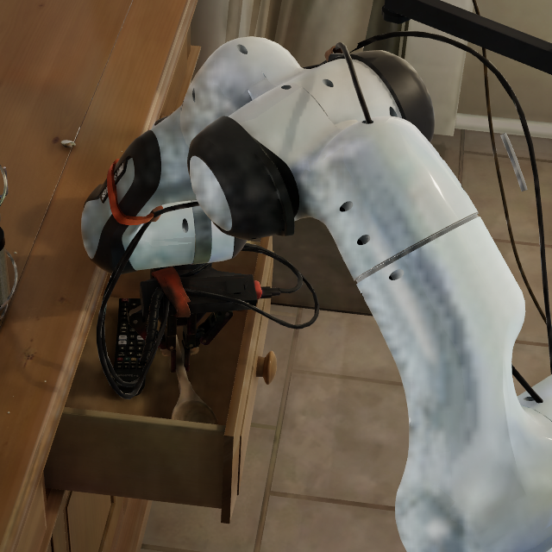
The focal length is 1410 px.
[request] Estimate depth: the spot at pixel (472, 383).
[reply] Its depth is about 1.04m.
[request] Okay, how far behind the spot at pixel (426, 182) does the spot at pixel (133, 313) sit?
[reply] 0.66m.
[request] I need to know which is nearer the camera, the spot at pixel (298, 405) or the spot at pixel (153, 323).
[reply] Pretty sure it's the spot at pixel (153, 323).
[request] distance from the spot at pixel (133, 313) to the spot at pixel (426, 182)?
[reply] 0.73m or so.
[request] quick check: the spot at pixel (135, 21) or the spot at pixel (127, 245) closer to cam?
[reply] It looks like the spot at pixel (127, 245) is nearer.
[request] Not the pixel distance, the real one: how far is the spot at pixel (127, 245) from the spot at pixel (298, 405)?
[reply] roughly 1.22m
